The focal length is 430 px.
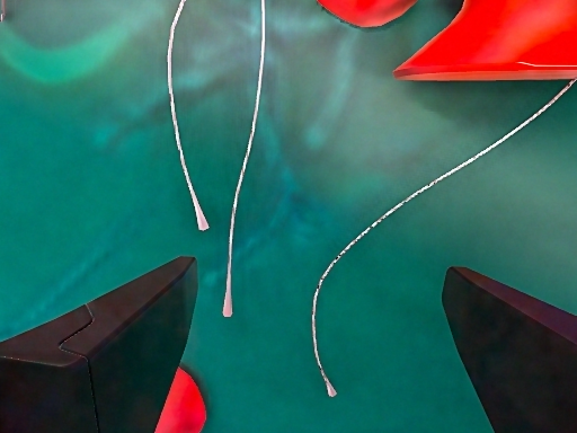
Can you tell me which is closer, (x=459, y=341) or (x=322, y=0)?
(x=459, y=341)

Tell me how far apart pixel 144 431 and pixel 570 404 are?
7.2 cm

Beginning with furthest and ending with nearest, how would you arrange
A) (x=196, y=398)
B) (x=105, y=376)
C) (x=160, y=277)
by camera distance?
(x=196, y=398)
(x=160, y=277)
(x=105, y=376)

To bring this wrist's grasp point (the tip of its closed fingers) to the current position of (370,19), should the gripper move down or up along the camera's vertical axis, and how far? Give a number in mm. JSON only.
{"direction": "up", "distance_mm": 89}

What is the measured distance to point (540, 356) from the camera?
0.246ft

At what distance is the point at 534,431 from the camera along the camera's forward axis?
3.01 inches

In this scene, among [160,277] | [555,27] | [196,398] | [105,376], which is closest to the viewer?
[105,376]

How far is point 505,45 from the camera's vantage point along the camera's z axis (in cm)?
12.1

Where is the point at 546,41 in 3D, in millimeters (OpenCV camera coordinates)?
(71, -48, 119)

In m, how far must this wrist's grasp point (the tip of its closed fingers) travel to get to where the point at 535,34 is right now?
0.090

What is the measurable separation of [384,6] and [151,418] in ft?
0.486

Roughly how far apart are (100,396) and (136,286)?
0.025 metres

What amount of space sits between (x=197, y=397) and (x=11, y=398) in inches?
6.52

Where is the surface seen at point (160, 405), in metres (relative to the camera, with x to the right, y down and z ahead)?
(-0.026, 0.038, 0.087)

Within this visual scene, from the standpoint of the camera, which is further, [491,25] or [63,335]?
[491,25]

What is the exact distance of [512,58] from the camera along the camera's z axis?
120mm

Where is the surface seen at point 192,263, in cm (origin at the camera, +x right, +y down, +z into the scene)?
(-2.3, 1.1, 10.2)

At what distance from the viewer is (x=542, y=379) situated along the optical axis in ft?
0.244

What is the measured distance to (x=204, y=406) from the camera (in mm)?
199

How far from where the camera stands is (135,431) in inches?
2.99

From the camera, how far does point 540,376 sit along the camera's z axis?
7.5 centimetres

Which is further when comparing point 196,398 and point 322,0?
point 196,398

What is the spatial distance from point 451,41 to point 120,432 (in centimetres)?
12.9

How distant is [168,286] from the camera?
0.086m

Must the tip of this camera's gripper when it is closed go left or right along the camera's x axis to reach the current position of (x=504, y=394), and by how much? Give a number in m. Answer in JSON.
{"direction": "right", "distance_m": 0.034}

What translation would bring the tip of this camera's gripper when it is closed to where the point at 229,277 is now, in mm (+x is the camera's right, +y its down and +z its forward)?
(-31, 7, 56)
